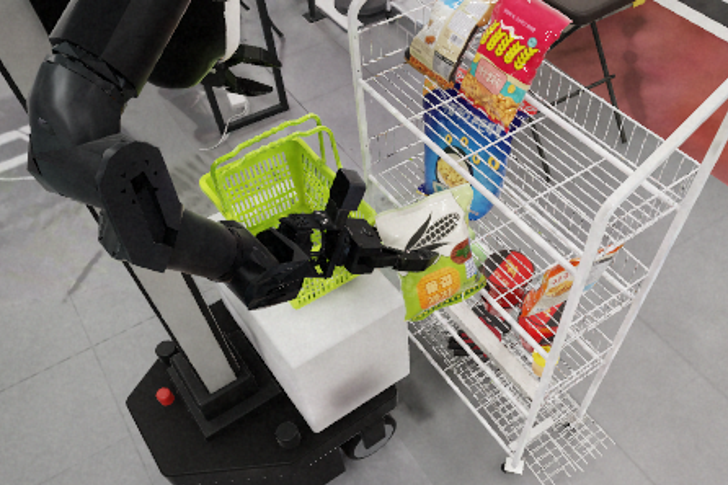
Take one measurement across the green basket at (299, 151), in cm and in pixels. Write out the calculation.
Real span ≈ 28.1 cm
Edge pixels: (217, 207), (337, 150)
Apparent span = √((337 - 217)² + (207 - 150)²) = 133 px
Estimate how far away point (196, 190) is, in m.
2.398
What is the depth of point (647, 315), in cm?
201.2
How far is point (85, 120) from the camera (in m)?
0.532
